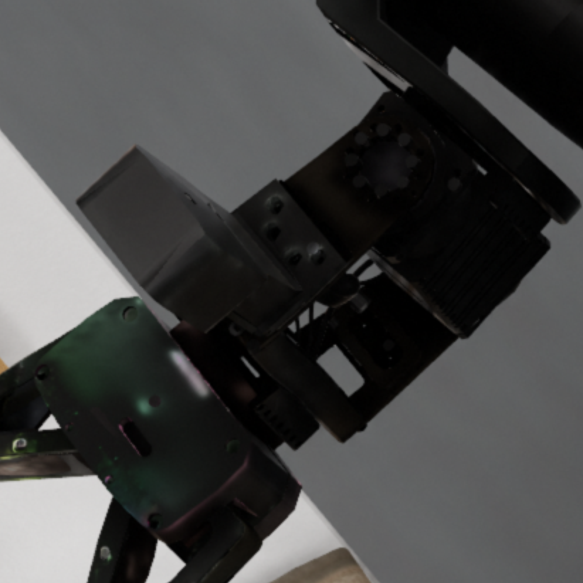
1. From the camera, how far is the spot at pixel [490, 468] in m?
It's about 2.82 metres away.
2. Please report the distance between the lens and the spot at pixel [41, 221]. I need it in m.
It's about 1.96 metres away.
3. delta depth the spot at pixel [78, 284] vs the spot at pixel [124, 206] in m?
About 0.30 metres.
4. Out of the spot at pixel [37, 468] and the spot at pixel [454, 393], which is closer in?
Closer: the spot at pixel [37, 468]
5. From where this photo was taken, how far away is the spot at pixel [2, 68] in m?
Roughly 2.94 metres.
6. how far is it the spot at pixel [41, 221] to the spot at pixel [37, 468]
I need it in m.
0.21 metres or so.
